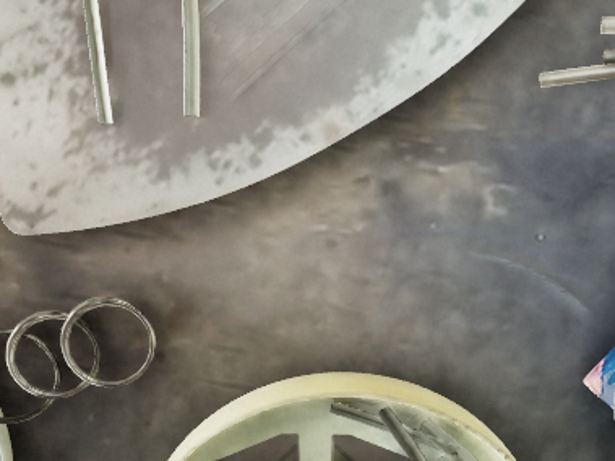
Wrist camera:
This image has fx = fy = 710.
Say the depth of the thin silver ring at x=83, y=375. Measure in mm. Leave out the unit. 171
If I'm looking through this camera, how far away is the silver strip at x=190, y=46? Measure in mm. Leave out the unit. 153
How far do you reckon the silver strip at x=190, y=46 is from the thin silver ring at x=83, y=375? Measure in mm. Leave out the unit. 82
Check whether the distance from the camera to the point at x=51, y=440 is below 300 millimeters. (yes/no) yes
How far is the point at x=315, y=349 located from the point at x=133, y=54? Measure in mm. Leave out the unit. 81
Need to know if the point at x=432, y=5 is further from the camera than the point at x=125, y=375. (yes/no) no
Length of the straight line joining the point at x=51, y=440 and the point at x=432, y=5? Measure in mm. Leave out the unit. 139
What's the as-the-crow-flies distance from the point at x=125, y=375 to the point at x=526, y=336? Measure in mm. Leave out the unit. 100
